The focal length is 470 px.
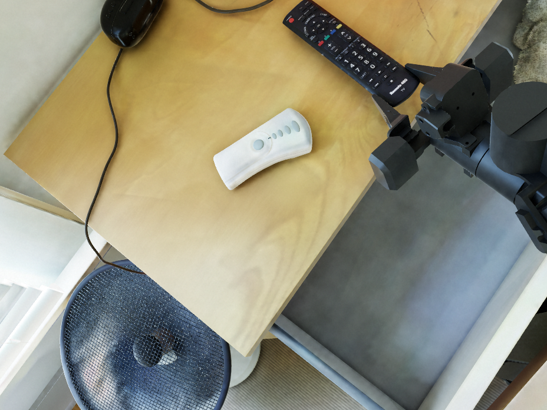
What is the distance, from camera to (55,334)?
1.141 metres

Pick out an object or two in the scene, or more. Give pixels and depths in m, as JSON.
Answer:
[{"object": "black rounded box", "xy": [141, 6], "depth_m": 0.680}, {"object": "black remote controller", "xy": [397, 90], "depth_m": 0.553}, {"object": "black cable", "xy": [117, 135], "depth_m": 0.670}, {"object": "white remote controller", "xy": [287, 131], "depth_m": 0.585}]

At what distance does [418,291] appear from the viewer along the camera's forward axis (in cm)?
75.2

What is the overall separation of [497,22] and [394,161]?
522 mm

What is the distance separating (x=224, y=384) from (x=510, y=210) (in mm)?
562

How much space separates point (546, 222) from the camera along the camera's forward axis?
1.348 ft

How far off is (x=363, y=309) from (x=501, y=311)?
220 millimetres

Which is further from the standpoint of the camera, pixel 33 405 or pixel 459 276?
pixel 33 405

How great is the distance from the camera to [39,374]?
3.869 feet

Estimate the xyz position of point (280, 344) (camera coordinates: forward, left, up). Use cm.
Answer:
(130.0, -1.9, -38.2)

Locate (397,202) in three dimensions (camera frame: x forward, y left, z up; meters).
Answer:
(0.795, -0.209, 0.004)

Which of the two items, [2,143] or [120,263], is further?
[120,263]

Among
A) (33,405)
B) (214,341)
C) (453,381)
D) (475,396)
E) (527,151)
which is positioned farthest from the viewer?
(33,405)

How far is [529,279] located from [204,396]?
1.973 ft

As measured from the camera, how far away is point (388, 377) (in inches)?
28.77

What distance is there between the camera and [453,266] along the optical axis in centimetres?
75.0

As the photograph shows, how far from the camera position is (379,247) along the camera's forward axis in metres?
0.783

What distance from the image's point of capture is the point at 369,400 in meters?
0.585
